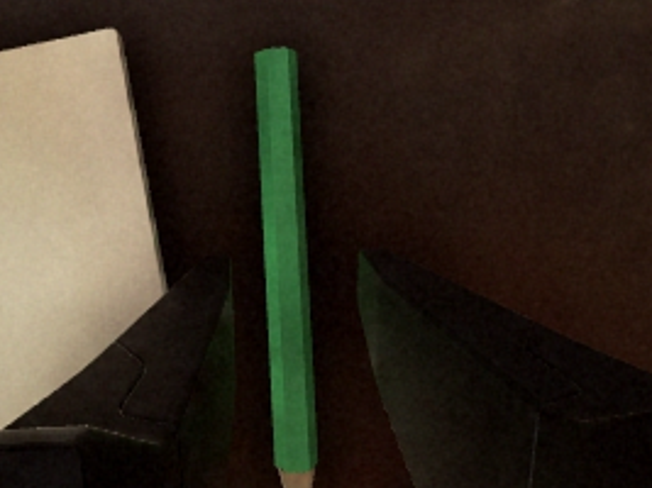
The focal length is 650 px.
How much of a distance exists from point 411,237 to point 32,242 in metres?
0.07

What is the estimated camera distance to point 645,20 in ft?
0.43

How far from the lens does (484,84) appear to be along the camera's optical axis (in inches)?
5.04

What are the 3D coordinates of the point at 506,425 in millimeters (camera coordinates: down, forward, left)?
(16, 66, -16)

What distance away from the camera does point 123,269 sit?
0.12 m

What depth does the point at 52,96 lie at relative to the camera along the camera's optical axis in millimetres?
109

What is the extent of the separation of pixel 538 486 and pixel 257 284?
0.07 metres

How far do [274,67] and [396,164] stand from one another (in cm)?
3.1

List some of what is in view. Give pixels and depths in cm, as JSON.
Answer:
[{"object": "green pencil", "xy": [274, 81], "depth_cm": 11.5}]

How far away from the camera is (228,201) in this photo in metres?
0.12

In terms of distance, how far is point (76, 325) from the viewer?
0.376 feet

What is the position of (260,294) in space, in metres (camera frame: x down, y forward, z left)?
(0.008, 0.126, 0.013)

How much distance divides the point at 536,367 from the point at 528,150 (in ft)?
0.24

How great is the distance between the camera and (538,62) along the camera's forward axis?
0.424ft

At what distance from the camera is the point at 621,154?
0.13 m
